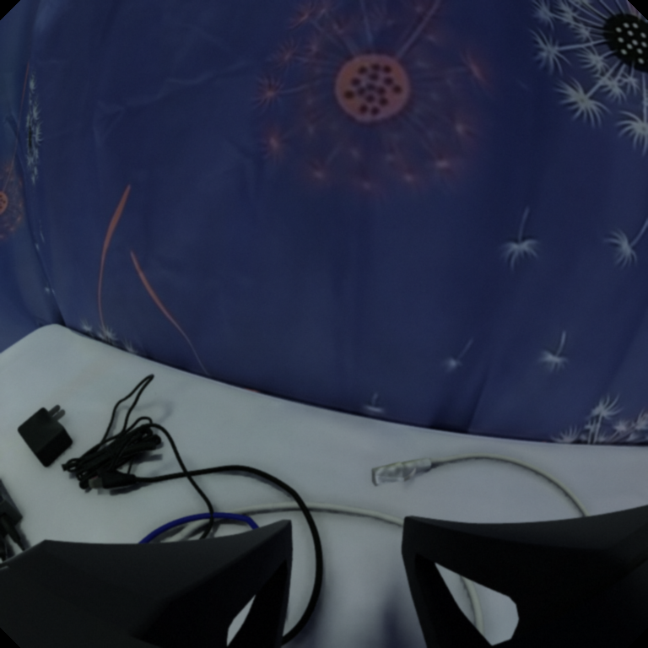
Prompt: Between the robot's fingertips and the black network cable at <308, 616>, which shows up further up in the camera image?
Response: the robot's fingertips

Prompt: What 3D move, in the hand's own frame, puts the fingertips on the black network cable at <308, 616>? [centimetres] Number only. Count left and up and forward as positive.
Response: [1.5, -7.0, 3.1]

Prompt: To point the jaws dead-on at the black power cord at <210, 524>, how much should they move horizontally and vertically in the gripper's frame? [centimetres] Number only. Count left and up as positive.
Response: [7.7, -4.5]

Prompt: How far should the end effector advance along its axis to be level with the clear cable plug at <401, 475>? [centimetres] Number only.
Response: 11.5

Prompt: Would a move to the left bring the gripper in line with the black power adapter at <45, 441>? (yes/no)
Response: yes

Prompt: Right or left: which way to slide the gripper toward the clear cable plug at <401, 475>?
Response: right

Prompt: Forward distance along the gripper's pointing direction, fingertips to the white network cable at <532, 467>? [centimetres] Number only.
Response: 11.0

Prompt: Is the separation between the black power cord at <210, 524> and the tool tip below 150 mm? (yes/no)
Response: yes

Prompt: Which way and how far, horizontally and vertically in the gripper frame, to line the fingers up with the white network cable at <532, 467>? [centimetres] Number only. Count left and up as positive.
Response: [-15.6, -3.1]

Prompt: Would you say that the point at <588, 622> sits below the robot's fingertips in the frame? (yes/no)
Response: yes

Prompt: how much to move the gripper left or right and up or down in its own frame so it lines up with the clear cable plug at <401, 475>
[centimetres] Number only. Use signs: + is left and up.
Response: [-4.6, -2.2]

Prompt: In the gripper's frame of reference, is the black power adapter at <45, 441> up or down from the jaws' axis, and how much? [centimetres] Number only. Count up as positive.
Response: -1.9

